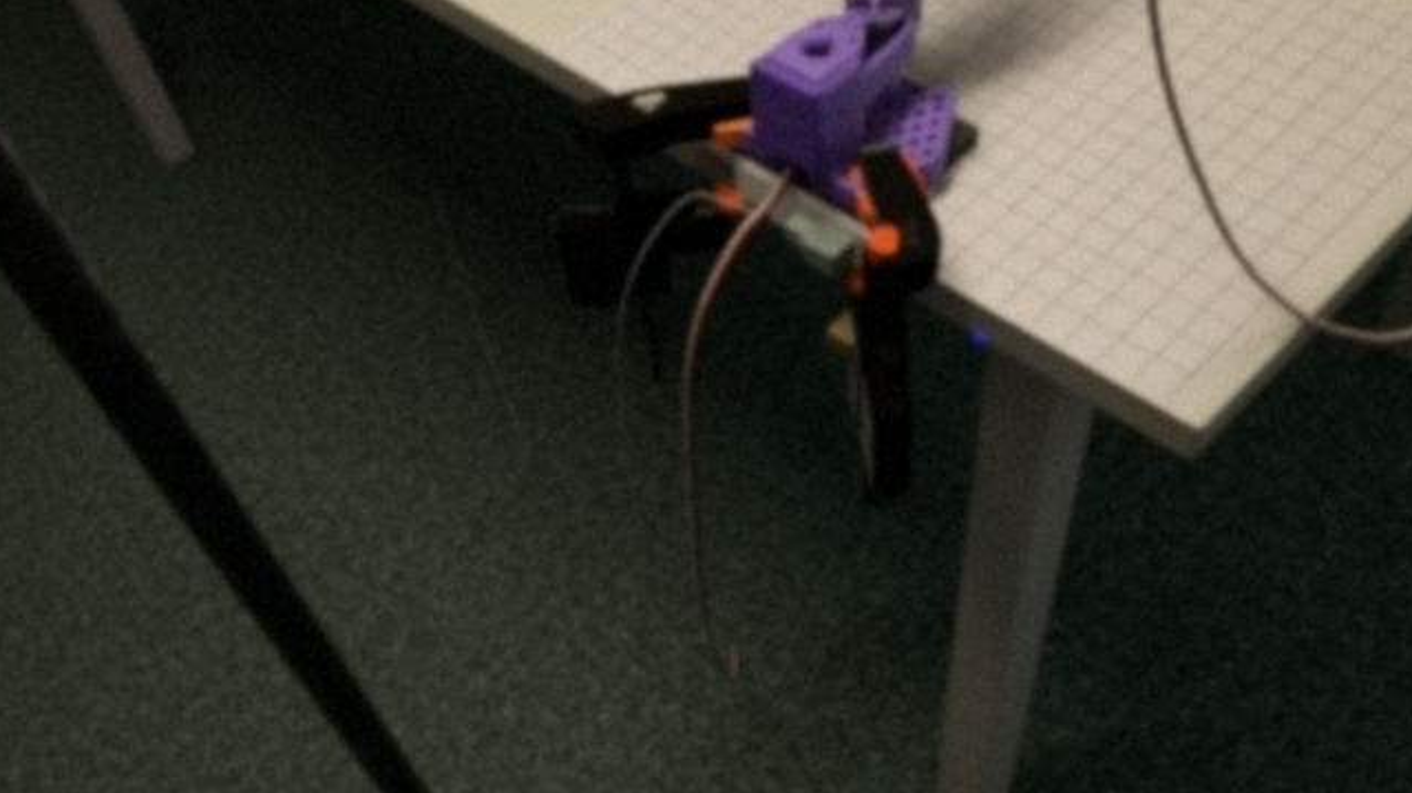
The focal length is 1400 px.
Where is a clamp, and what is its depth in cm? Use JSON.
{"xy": [719, 104], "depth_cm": 72.1}
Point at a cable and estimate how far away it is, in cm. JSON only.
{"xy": [732, 250], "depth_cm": 73.8}
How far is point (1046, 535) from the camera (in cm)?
86.4
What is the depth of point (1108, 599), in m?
1.343
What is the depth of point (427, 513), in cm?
156.3
